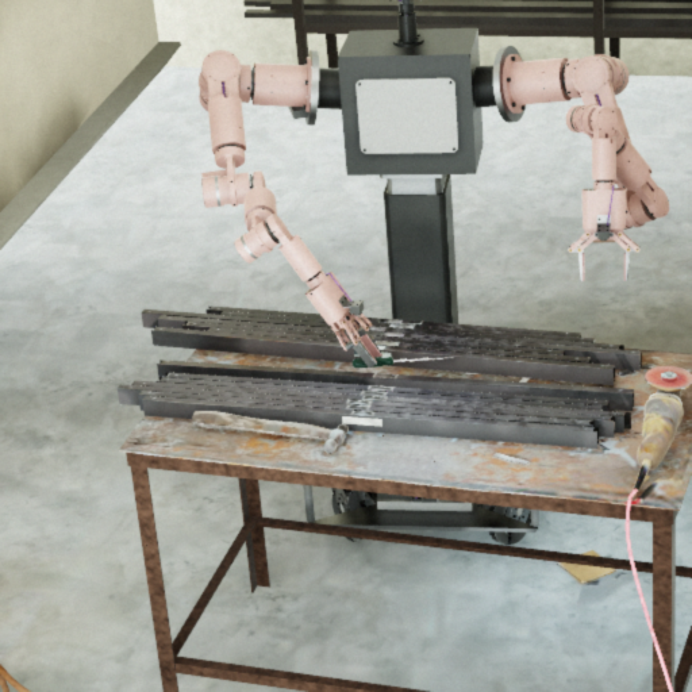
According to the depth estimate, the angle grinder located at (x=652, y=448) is 360 cm from the camera.
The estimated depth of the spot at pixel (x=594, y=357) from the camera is 399 cm.
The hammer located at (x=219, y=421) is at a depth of 387 cm.
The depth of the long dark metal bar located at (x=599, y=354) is 398 cm.
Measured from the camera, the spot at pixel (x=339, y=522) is 458 cm away.
